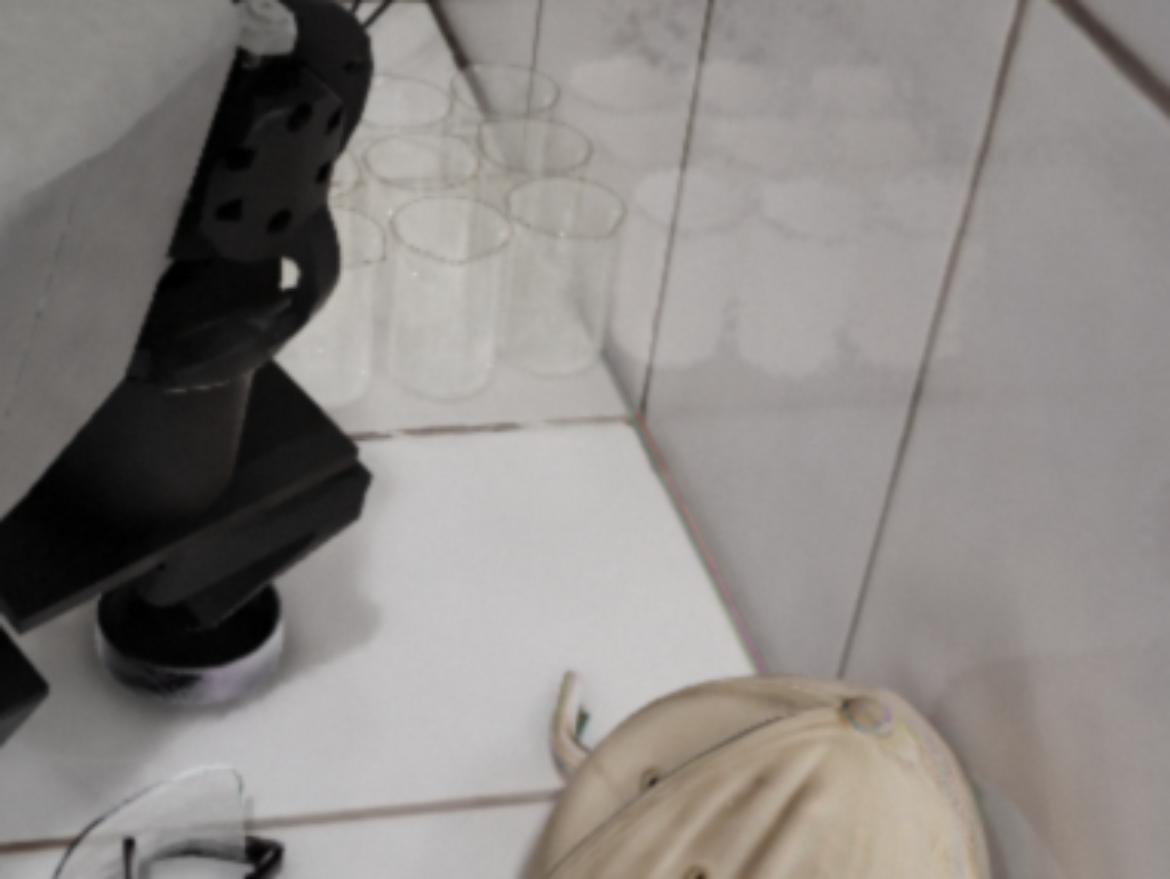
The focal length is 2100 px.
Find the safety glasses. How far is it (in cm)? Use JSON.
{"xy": [212, 803], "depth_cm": 63.5}
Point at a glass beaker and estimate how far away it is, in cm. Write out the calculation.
Position in the image: (531, 329)
Edge pixels: (555, 376), (568, 175)
Size in pixels = √((568 − 555)² + (376 − 175)²) = 201 px
True size ≈ 8.3 cm
Depth = focal length × true size / size in pixels = 2100 × 8.3 / 201 = 86.7 cm
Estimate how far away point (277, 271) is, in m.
0.470
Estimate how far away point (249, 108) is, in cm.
39.8
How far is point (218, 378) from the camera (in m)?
0.451
